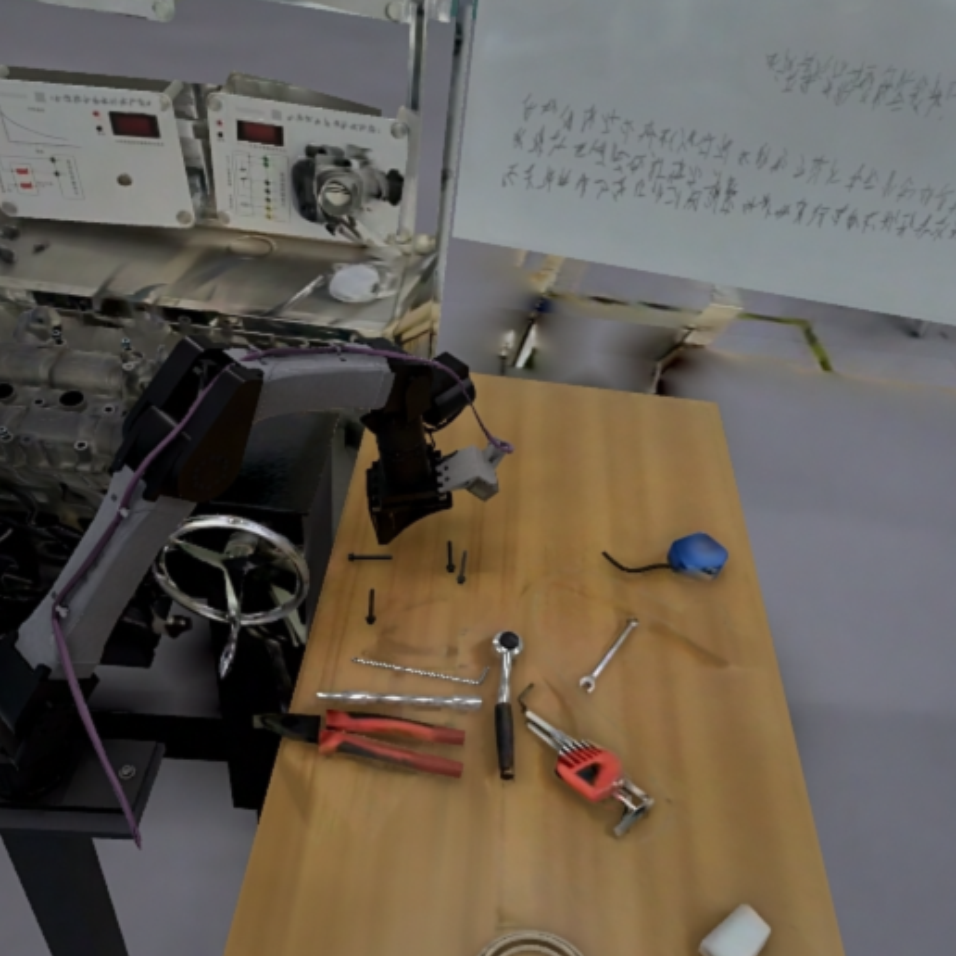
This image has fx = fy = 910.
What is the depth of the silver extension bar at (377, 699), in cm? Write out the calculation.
Real size ≈ 18.1 cm
Edges: (317, 697), (481, 703)
Size in the image = sqrt((481 - 317)^2 + (703 - 697)^2) = 164 px
Depth = focal length * real size / size in the image = 910 * 18.1 / 164 = 100.4 cm
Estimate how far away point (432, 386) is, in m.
1.045
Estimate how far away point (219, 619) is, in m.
1.162
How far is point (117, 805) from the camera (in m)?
0.870
